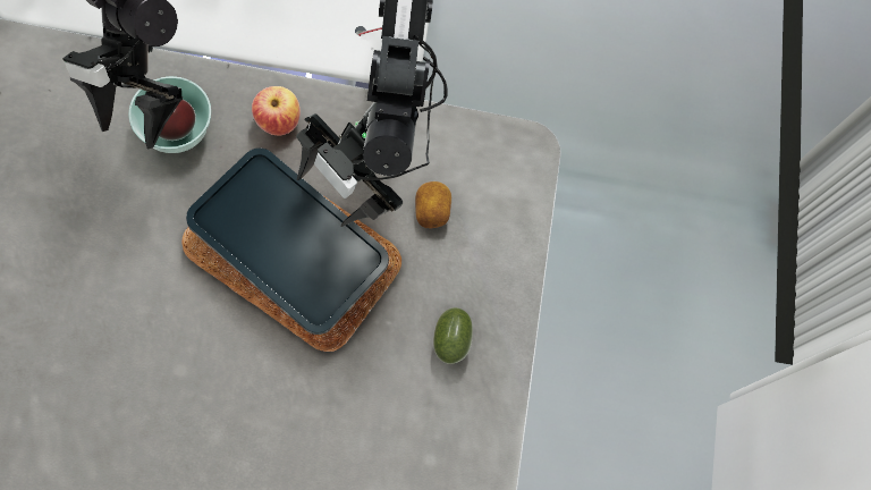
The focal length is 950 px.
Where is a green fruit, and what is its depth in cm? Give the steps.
Position in the image: (453, 337)
Opposite edges: (453, 307), (453, 364)
Apparent size = 364 - 307 = 57 px
Actual size ≈ 8.3 cm
Depth = focal length · actual size / apparent size = 950 · 8.3 / 57 = 138.3 cm
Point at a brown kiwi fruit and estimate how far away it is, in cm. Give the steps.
Position in the image: (440, 202)
Opposite edges: (433, 181), (433, 227)
Apparent size = 227 - 181 = 46 px
Actual size ≈ 7.2 cm
Depth = focal length · actual size / apparent size = 950 · 7.2 / 46 = 148.7 cm
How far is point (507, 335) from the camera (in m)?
1.44
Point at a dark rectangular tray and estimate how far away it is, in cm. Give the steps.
Position in the image: (284, 243)
Opposite edges: (219, 179), (357, 300)
Apparent size = √((357 - 219)² + (300 - 179)²) = 184 px
Actual size ≈ 27.2 cm
Depth = focal length · actual size / apparent size = 950 · 27.2 / 184 = 140.4 cm
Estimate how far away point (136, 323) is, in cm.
138.7
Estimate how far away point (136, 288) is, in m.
1.40
